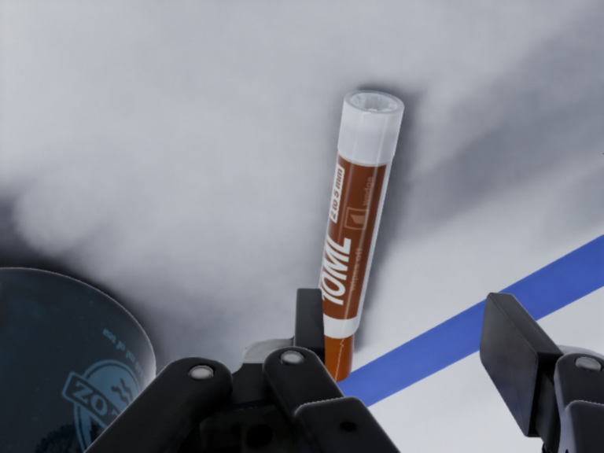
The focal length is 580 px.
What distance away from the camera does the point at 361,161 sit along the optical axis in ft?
0.571

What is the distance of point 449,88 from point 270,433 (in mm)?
118

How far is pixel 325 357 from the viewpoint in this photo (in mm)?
223

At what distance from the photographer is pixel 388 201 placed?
20.3cm

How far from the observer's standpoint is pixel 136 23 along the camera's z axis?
168 mm

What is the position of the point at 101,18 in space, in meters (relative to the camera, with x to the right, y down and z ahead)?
(-0.058, -0.060, 0.168)

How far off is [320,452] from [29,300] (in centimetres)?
15.2

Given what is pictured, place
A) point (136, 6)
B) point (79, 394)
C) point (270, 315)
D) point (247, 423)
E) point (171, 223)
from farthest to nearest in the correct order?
point (270, 315)
point (171, 223)
point (79, 394)
point (136, 6)
point (247, 423)

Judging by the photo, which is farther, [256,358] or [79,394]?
[79,394]

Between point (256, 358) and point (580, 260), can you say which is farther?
point (580, 260)

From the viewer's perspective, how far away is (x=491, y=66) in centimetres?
17.6

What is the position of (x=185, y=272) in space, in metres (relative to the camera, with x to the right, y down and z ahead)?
(-0.045, 0.018, 0.221)

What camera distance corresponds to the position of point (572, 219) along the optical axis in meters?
0.207

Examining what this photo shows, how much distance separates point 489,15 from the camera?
0.167 m

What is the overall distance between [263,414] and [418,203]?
111mm

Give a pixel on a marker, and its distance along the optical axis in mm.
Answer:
(342, 303), 206 mm

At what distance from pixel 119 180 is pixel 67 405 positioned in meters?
0.075

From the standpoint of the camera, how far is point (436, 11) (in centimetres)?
16.6
